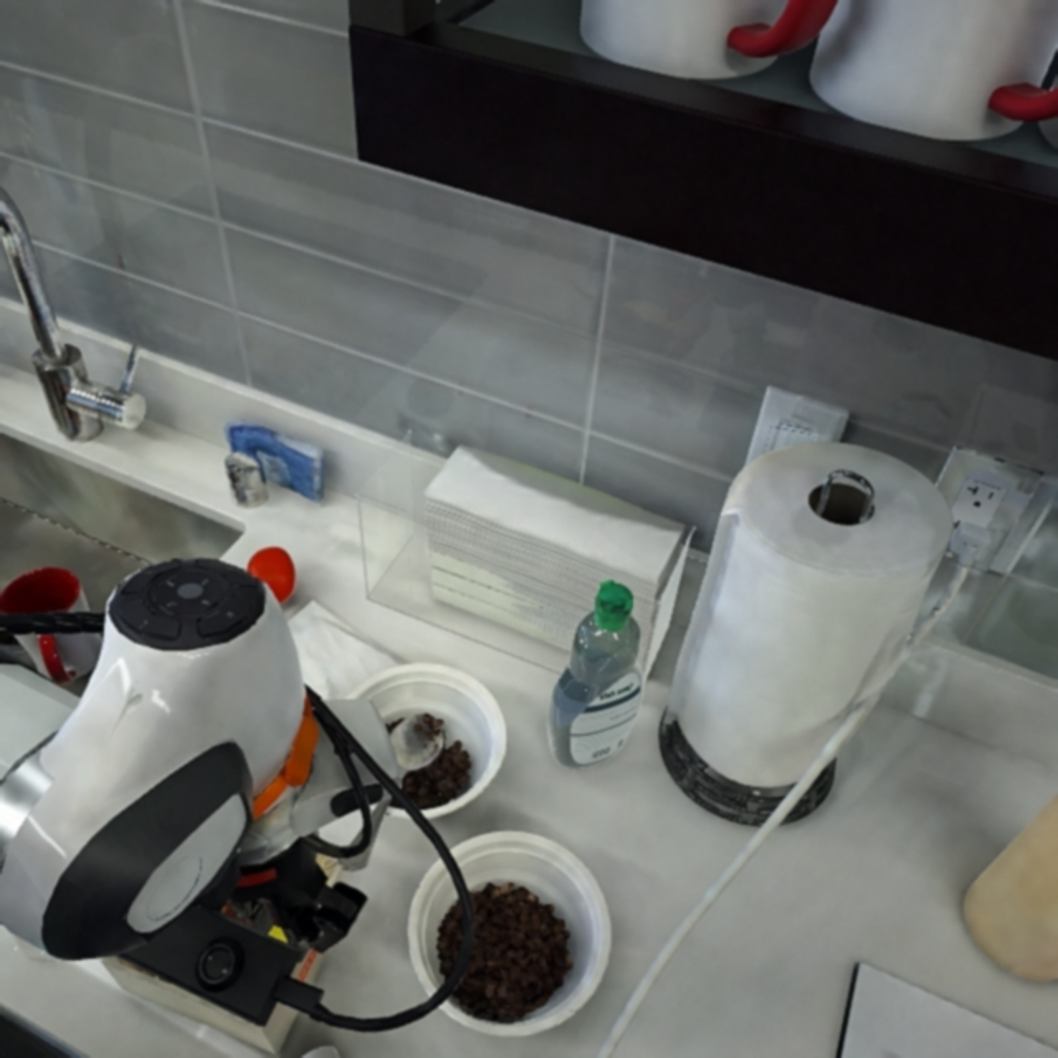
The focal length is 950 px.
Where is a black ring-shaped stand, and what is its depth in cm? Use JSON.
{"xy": [751, 807], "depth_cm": 84.7}
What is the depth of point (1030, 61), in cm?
32.5
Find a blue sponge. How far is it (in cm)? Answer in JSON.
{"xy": [295, 457], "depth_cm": 107.5}
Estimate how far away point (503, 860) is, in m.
0.793
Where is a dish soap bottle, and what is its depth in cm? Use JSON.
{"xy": [597, 716], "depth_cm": 81.9}
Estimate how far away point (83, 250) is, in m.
1.056
